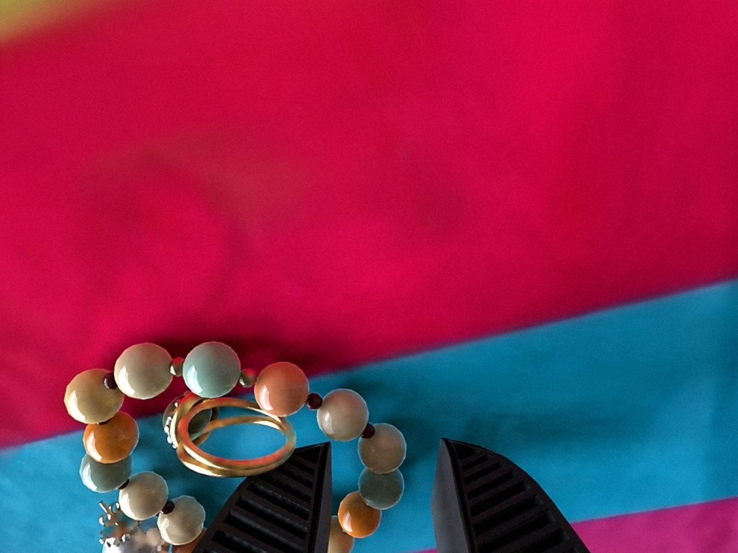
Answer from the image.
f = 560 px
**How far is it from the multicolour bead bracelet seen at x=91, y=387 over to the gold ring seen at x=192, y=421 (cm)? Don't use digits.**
two centimetres

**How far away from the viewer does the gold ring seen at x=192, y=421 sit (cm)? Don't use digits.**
ten centimetres

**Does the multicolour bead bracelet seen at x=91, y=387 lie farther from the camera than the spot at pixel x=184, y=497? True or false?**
false

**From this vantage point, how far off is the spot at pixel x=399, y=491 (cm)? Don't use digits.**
eleven centimetres

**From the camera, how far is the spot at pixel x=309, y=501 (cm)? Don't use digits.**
ten centimetres

